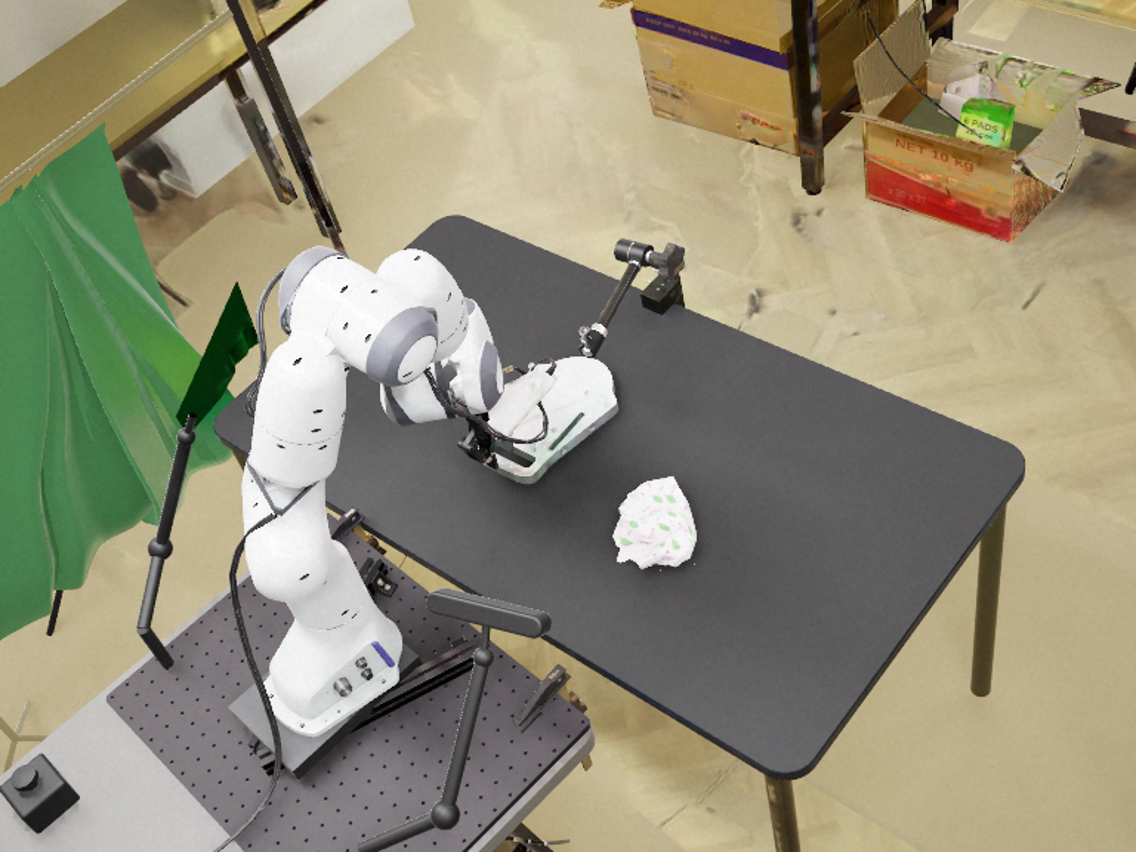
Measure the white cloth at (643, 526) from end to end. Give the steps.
Real span: about 12.9 cm
Endpoints: (613, 531), (692, 518)
Span in pixels = sqrt((692 - 613)^2 + (531 - 518)^2) = 80 px
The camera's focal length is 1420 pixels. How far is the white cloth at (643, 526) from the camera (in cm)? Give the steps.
Distance from the camera = focal length * real span / span in pixels = 1420 * 12.9 / 80 = 229.0 cm
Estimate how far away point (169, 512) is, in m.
2.194
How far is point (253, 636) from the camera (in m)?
2.286
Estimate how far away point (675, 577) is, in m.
2.215
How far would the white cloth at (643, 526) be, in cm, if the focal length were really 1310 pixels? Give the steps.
Distance from the camera = focal length * real span / span in pixels = 1310 * 12.9 / 80 = 211.2 cm
